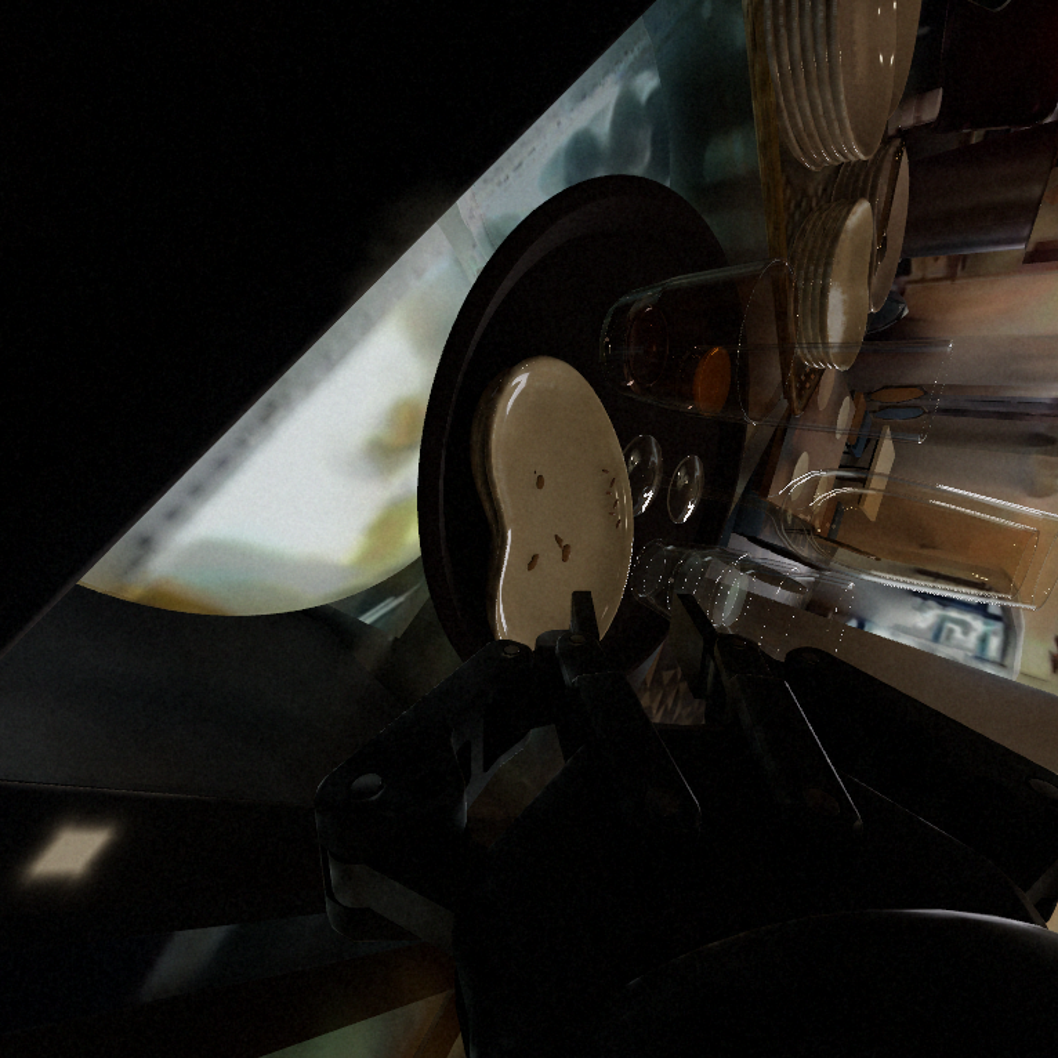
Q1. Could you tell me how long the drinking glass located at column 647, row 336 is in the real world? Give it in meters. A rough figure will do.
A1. 0.12 m

